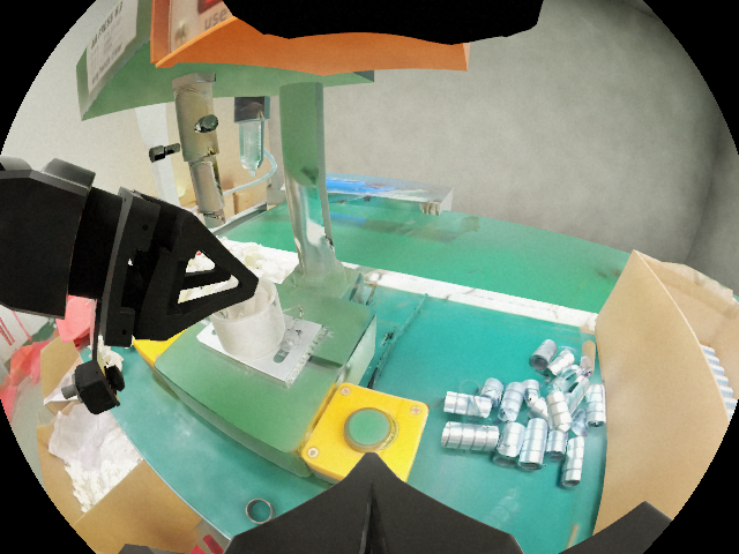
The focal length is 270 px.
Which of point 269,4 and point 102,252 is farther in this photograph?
point 102,252

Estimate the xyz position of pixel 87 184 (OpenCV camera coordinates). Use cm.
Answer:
(-12.3, -4.1, 6.5)

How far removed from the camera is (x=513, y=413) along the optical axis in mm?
201

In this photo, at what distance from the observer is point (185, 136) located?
0.354 feet

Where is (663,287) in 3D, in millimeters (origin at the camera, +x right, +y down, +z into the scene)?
(276, 10, 142)

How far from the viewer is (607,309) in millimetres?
254

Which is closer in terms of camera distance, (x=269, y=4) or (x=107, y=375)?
(x=269, y=4)

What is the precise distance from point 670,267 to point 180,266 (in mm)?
475

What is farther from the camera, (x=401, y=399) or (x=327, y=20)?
(x=401, y=399)

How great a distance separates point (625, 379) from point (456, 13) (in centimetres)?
31.5

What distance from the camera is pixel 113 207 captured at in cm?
8.2

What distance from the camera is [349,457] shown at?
0.136 meters

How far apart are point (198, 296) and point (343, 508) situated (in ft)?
1.231

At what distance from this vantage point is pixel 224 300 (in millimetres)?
148

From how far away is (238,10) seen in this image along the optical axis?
0.008 meters

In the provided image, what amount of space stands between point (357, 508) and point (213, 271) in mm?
185

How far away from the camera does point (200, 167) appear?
0.122m
